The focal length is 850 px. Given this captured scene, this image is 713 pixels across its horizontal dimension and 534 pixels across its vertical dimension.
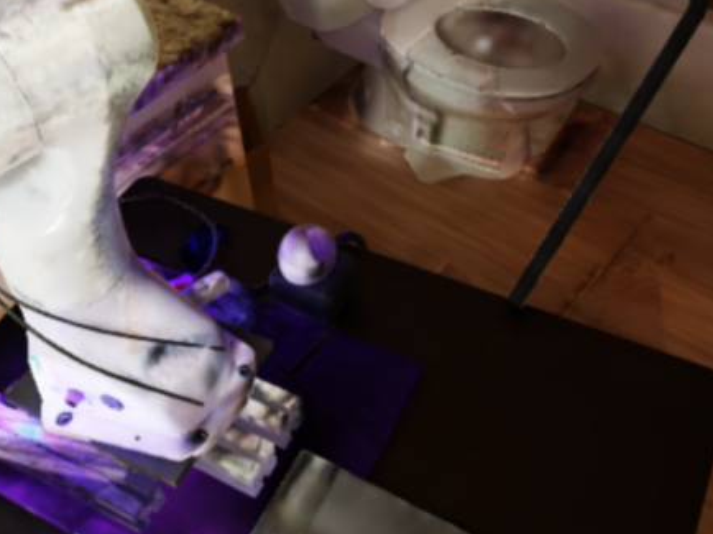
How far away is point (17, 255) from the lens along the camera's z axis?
2.133ft

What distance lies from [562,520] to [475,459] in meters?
0.09

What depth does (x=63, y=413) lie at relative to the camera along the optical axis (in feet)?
2.59

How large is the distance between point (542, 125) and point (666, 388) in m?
1.49

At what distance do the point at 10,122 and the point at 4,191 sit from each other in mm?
118

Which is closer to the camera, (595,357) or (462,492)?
(462,492)

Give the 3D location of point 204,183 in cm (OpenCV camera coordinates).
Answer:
(-22.8, -12.6, 125.4)

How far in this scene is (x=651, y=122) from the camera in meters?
2.25

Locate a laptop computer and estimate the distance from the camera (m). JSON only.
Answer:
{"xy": [312, 533], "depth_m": 0.750}

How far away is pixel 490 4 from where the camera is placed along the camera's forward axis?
6.730 feet

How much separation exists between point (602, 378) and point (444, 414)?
16.7 centimetres

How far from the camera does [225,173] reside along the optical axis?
132.7 cm

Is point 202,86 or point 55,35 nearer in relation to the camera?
point 55,35

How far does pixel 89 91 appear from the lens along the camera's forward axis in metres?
0.59

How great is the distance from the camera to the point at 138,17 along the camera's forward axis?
1.974ft

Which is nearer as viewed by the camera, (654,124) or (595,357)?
(595,357)

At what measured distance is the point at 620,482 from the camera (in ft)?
2.65

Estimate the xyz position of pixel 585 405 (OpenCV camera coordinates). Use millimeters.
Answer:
(226, 137, 862)
